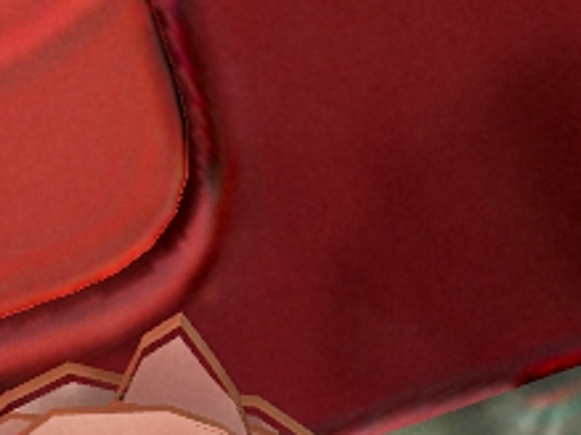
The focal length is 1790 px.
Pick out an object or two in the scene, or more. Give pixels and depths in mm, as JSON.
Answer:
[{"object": "sausage slice", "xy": [176, 372], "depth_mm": 141}]

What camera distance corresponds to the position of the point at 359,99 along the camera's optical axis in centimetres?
23.7

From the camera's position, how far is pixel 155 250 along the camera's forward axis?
24.0 centimetres

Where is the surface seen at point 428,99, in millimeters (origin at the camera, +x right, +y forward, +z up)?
(18, 238, 16)

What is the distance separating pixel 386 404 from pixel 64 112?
6.0cm

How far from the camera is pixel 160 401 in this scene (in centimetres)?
14.1

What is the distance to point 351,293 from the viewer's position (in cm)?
24.1

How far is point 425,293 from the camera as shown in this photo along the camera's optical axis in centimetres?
24.2

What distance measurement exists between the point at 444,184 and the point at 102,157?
0.046 metres

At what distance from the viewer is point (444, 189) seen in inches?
9.45

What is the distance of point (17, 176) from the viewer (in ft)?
0.743

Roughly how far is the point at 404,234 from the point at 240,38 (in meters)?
0.034

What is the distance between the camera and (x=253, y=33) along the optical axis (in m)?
0.236

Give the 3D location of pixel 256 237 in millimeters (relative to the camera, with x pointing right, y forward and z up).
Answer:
(-5, 241, -3)

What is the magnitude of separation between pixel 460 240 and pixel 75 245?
5.2 cm
